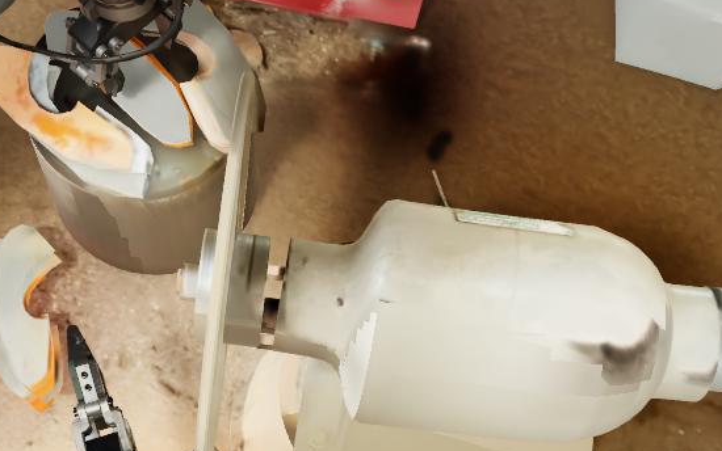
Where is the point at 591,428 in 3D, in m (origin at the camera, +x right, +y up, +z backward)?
(0.148, -0.130, -0.742)

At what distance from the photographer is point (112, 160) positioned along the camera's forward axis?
40.88 inches

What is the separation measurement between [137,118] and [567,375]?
1.635ft

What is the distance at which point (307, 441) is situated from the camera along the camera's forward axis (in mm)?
851

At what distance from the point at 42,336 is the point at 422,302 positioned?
56.5cm

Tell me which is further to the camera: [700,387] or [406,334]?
[700,387]

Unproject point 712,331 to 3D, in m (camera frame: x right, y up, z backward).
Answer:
(0.231, -0.069, -0.757)

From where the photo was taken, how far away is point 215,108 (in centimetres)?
105.9

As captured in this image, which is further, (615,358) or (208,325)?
(615,358)

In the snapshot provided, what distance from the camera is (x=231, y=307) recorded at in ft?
2.40

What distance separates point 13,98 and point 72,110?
0.166 ft

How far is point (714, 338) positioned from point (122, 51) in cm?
58.4

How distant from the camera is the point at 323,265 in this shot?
0.74 meters

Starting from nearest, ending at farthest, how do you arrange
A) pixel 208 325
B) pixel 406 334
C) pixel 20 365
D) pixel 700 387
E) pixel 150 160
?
1. pixel 208 325
2. pixel 406 334
3. pixel 700 387
4. pixel 150 160
5. pixel 20 365

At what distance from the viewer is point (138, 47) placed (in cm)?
107.3

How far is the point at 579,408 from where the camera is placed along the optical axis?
0.72 m

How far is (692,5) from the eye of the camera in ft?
4.10
